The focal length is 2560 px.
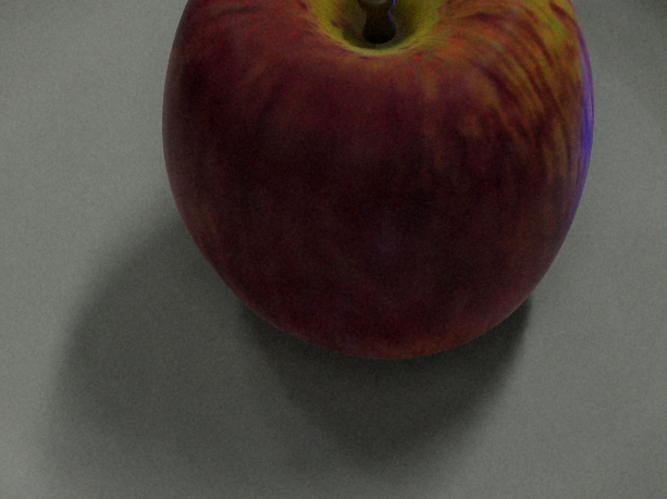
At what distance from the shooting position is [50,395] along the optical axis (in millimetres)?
431

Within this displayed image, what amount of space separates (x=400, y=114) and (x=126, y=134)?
0.09 metres

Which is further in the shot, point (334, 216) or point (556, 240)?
point (556, 240)

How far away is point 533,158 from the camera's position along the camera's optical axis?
1.304ft

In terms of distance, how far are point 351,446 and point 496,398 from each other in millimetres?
27

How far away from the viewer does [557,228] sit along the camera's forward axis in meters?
0.42

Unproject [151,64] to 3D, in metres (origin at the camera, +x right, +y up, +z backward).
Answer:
(-0.034, 0.035, -0.477)

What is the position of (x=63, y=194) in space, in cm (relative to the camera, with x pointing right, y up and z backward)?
(-4.8, 1.0, -45.7)

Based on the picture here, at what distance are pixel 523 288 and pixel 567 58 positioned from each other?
42mm

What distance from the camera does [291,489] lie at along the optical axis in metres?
0.42

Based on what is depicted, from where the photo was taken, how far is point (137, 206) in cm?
45.6

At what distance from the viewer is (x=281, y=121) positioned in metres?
0.39

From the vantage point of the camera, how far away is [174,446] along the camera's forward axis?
16.77 inches

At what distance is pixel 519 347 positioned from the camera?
442 millimetres

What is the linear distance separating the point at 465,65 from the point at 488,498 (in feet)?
0.25

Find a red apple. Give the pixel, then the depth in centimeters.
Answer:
[431, 198], 39.1 centimeters

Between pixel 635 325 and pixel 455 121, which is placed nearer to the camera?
pixel 455 121
